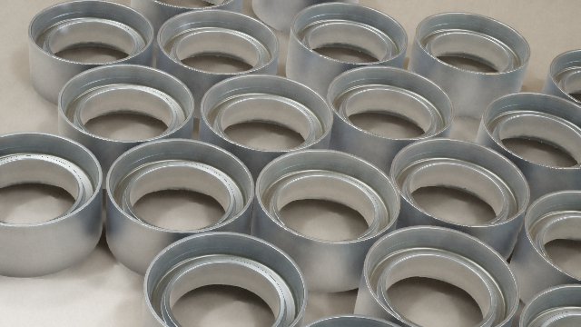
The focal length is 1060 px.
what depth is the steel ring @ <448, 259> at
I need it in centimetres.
Around 49.5 centimetres.

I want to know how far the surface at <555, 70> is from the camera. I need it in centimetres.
Around 63.5 centimetres.

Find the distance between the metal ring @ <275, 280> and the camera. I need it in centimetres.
Around 47.5 centimetres.

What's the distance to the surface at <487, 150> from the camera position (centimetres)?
Around 55.2 centimetres.

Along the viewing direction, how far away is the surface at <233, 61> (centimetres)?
Around 65.0 centimetres.

